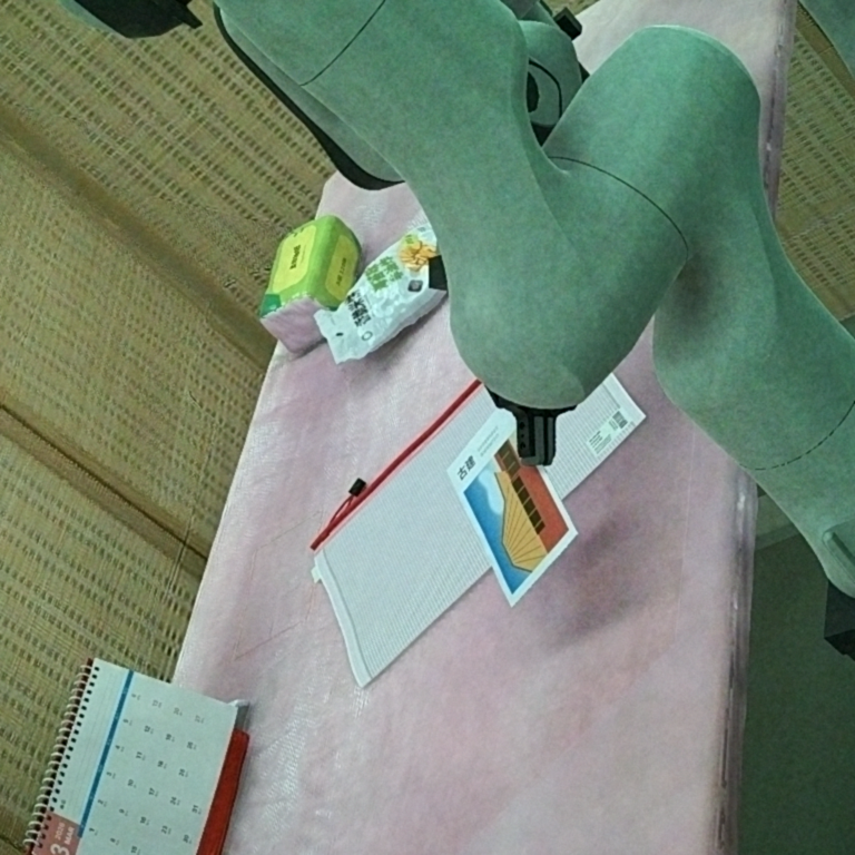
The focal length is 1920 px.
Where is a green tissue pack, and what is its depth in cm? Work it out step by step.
Location: (286, 311)
Opposite edges: (275, 336), (342, 221)
Size in pixels = √((342 − 275)² + (336 − 221)²) = 133 px
Real size ≈ 15.9 cm
Distance = focal length × real size / size in pixels = 1920 × 15.9 / 133 = 229.5 cm
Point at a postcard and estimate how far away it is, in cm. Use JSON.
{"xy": [513, 548], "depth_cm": 152.7}
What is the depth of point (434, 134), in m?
1.08
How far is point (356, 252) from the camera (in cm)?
222.1
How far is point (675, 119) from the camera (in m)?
1.12
